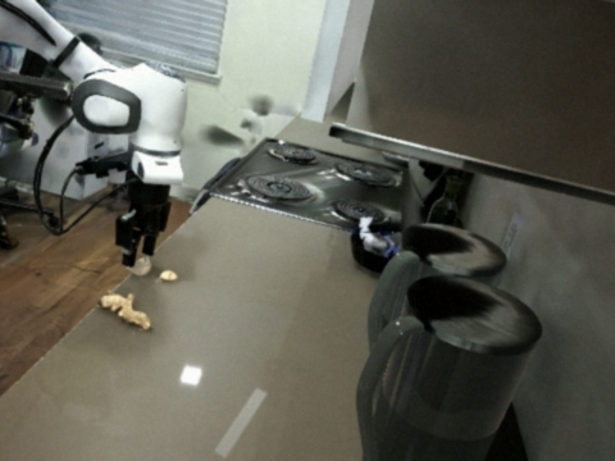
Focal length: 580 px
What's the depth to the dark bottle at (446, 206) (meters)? 1.357m.
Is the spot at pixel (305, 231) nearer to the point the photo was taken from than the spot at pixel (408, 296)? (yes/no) no
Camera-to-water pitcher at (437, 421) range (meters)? 0.638m from the camera.
